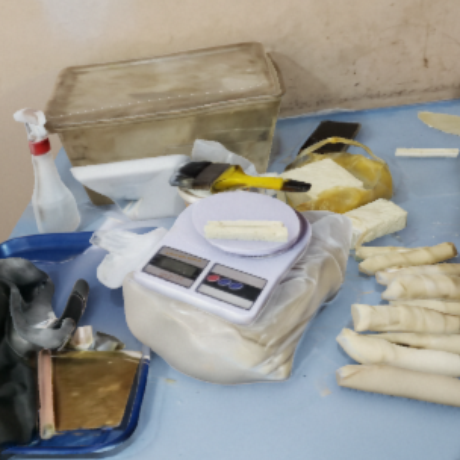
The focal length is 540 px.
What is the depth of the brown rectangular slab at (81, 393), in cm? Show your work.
Actual size ≈ 10.7 cm
Edge pixels: (39, 393), (130, 393)
Size in the image = 130 - 39 = 91 px
Distance = focal length * actual size / size in the image = 540 * 10.7 / 91 = 63.5 cm
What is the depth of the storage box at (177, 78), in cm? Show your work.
Actual size ≈ 40.0 cm
Edge pixels: (45, 102), (267, 63)
Size in the image = sqrt((267 - 45)^2 + (102 - 63)^2) = 225 px
Distance = focal length * actual size / size in the image = 540 * 40.0 / 225 = 96.0 cm
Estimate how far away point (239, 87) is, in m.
0.906
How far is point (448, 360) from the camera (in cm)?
55.8
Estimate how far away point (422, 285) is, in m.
0.630
